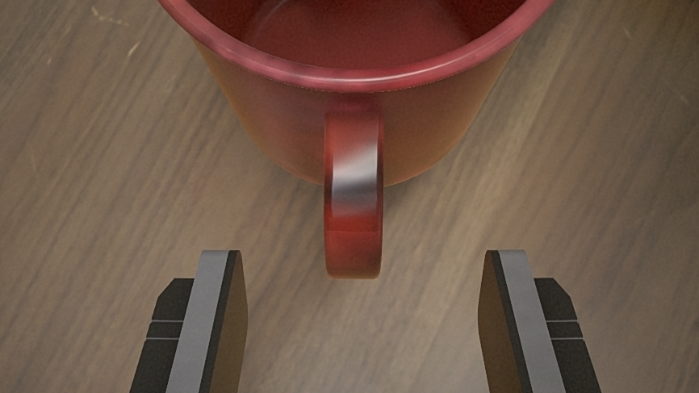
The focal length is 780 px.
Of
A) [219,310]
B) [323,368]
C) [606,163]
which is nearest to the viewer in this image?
[219,310]

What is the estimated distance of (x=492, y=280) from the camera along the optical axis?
0.14 metres

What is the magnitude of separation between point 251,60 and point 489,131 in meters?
0.20

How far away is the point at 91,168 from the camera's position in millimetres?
322

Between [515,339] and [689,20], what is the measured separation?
0.27m

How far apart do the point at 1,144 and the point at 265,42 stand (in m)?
0.15

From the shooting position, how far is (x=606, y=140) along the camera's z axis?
0.33 m

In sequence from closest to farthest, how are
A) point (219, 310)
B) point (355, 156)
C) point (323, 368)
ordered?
1. point (219, 310)
2. point (355, 156)
3. point (323, 368)

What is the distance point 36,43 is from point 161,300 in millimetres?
239

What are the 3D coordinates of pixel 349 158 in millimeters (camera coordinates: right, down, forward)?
(0, -8, 155)

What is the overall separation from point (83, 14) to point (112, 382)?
16.0 centimetres

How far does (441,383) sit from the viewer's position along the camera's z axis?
295 millimetres

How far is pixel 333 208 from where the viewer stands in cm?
15.6

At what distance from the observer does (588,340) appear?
0.30 meters

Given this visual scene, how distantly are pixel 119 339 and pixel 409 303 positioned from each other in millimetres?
113

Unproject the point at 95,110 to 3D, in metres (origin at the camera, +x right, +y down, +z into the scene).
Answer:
(-0.107, -0.036, 0.329)

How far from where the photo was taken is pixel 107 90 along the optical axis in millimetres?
332

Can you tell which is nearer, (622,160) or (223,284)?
(223,284)

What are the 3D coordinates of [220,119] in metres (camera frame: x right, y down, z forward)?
(-0.054, -0.032, 0.328)

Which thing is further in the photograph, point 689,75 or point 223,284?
point 689,75

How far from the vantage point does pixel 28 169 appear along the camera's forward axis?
12.66 inches

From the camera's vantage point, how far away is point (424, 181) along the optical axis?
319 millimetres
